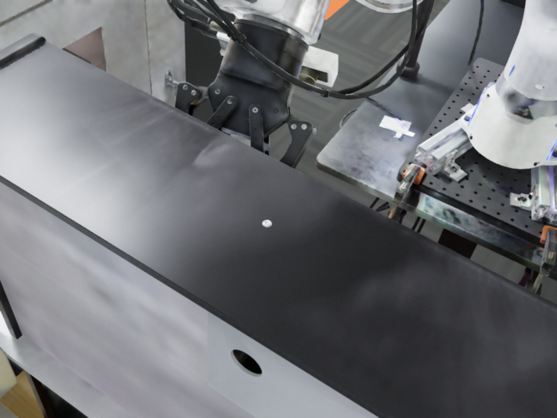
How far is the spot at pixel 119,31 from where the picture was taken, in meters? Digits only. 1.26
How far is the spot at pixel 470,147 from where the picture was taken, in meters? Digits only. 1.23
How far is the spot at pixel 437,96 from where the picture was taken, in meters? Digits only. 1.36
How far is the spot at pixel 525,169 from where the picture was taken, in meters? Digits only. 1.21
